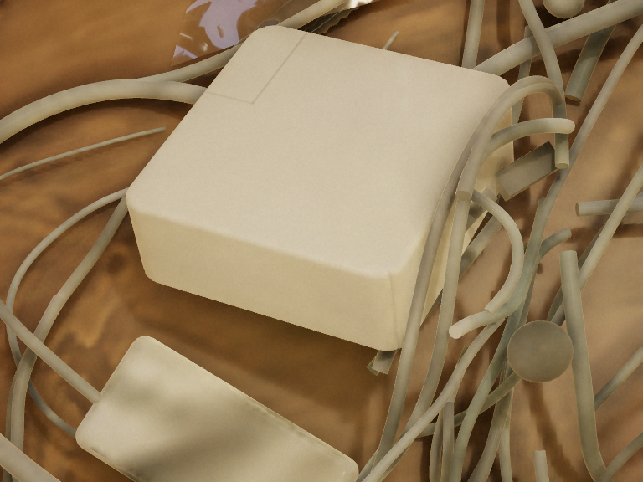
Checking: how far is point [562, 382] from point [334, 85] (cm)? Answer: 9.7 cm.
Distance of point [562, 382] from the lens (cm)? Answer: 43.3 cm.
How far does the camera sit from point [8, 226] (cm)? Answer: 44.0 cm.
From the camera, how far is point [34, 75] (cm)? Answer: 44.8 cm.
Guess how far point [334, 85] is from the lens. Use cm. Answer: 40.9 cm.
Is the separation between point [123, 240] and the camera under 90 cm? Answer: Yes.
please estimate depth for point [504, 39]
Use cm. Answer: 45.0 cm.
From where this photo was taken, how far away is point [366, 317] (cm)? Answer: 37.5 cm.
